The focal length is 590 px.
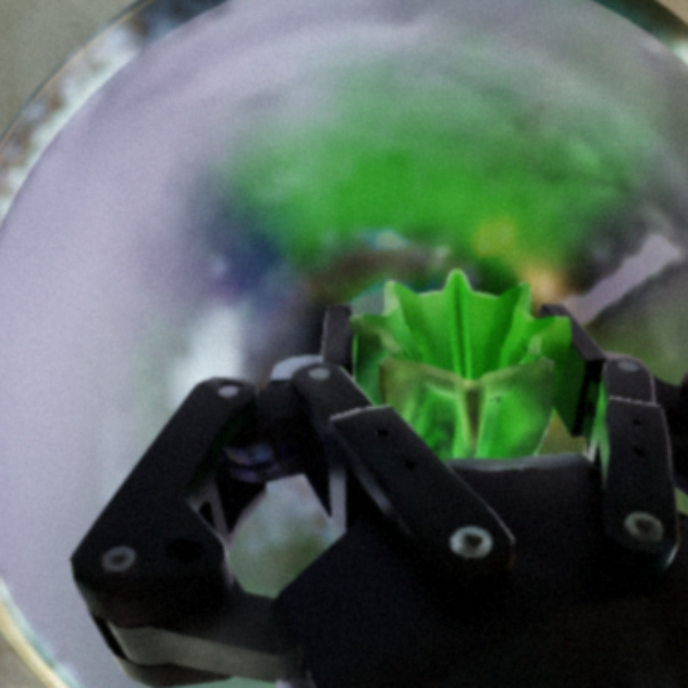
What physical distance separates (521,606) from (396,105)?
0.363 feet

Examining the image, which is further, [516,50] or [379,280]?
[379,280]

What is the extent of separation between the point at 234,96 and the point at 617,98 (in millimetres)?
82

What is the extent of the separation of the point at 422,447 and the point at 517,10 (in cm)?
8.1

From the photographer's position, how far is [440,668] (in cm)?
6.2

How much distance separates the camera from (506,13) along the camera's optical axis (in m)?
0.097

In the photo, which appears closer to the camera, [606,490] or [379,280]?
[606,490]

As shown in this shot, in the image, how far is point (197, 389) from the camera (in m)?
0.117

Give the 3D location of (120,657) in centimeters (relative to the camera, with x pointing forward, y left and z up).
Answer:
(7.9, 3.6, -4.8)

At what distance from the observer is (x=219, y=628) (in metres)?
0.075

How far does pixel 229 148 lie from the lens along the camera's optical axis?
0.126 m

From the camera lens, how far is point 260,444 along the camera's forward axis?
11.9 centimetres

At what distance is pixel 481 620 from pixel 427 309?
10.1 cm

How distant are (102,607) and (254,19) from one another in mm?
93

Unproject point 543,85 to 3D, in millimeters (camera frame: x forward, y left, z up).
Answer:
(119, -44, 59)

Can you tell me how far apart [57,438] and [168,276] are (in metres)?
0.047

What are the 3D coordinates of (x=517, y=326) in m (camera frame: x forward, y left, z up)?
(0.147, -0.044, 0.005)

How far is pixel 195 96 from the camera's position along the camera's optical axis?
103 mm

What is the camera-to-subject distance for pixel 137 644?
0.247 ft

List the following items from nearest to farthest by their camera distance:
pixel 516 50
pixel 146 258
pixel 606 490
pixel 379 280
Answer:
pixel 606 490 → pixel 516 50 → pixel 146 258 → pixel 379 280

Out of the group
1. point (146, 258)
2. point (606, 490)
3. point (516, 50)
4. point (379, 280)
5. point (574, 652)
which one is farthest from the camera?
point (379, 280)

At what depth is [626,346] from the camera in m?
0.165

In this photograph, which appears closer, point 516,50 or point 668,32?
point 668,32
